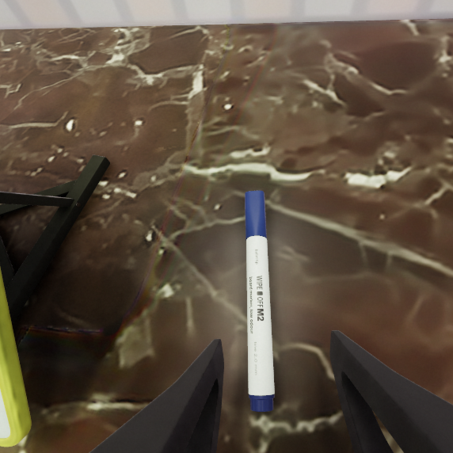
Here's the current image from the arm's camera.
> Forward gap along the gripper's axis between gripper tips and the blue marker cap? Report lengths in m.
0.103 m.
> So is the black whiteboard stand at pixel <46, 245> left of the fingers, or right of them?
Left.
> Work out how far left or right the blue marker cap is from the claw. Report lengths in m.
0.009 m left.
> Where does the spot at pixel <336, 37> sit laterally compared with the fingertips? Report lengths in m.
0.083 m right.
> Which way and how far, horizontally and vertically, to line the fingers up with the spot at pixel <284, 211>? Report lengths in m.
0.015 m right; 0.025 m up.
